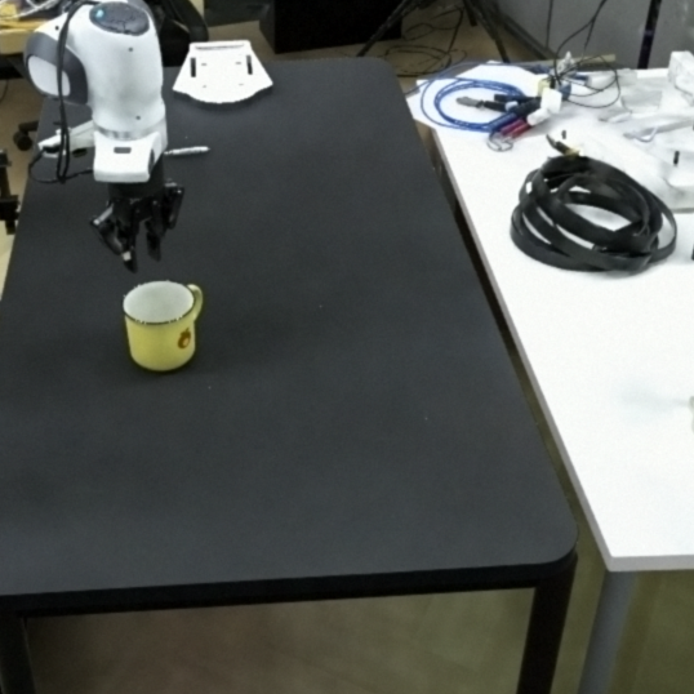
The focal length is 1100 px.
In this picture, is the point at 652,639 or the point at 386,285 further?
the point at 652,639

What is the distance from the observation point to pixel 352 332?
4.952 feet

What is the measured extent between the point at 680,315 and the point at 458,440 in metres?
0.444

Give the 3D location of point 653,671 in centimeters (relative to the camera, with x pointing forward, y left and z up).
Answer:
(200.3, -51.6, -54.8)

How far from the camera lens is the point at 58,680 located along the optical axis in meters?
1.923

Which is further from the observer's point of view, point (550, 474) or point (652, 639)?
point (652, 639)

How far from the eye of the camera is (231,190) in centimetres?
179.4

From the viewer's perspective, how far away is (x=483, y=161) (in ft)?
6.338

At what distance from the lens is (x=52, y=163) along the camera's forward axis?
6.082ft

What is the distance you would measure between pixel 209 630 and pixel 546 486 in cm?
93.0

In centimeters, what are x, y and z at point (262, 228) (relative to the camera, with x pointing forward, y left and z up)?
(170.5, 13.2, 18.5)

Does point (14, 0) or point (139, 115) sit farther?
point (14, 0)

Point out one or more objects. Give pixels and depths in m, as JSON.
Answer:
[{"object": "black coiled band", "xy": [613, 263], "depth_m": 1.655}, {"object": "metal plate", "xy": [226, 59], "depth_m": 2.151}, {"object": "yellow cup", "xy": [155, 302], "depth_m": 1.458}]

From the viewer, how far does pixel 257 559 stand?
120.0 centimetres

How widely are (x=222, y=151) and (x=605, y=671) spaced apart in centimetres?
101.1

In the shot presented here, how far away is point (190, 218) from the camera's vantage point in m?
1.723

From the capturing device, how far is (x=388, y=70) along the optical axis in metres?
2.165

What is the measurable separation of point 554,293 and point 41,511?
80.2 cm
